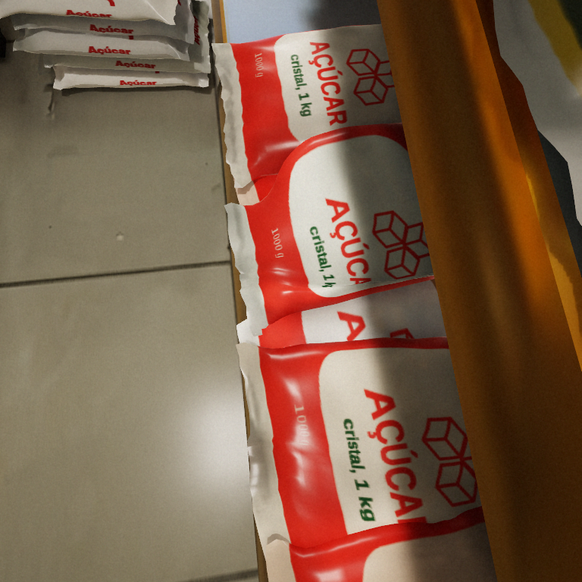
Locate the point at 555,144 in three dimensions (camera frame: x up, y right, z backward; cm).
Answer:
(3.7, 6.6, -9.8)

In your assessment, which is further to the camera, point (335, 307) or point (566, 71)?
point (335, 307)

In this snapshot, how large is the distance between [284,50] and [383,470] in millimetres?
360

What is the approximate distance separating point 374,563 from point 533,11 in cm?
29.6

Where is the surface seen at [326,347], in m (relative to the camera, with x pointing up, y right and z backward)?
(-0.042, 0.027, -0.294)

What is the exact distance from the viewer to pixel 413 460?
28.1cm

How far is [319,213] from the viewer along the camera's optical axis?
31.6 centimetres

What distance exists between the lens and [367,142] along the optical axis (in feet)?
1.07

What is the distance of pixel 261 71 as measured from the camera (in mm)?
350

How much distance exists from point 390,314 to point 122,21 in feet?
1.78

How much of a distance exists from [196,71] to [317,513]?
25.51 inches

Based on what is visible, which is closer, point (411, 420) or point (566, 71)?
point (566, 71)

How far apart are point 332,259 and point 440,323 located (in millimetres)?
104

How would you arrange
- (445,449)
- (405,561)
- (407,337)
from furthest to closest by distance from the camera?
1. (407,337)
2. (445,449)
3. (405,561)

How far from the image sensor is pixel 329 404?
0.28 meters

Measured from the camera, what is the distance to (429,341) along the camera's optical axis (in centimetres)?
30.7

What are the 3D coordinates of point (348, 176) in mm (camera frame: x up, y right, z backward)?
(93, 47, -321)

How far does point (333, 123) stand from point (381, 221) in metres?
0.10

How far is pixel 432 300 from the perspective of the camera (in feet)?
1.06

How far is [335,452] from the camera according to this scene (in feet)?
0.91

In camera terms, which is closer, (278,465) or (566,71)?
(566,71)

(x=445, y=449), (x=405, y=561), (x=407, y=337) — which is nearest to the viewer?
(x=405, y=561)

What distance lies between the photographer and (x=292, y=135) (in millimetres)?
336
